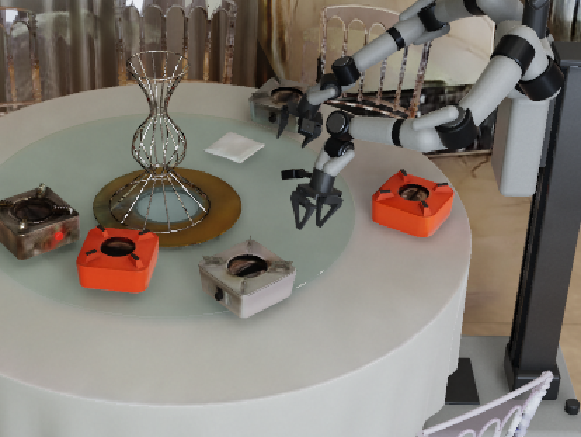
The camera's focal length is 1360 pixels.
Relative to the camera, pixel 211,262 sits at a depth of 10.3 ft.
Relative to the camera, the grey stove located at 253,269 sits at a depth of 10.3 ft.
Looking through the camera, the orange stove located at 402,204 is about 11.2 ft away.
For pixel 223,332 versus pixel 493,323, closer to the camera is pixel 223,332.
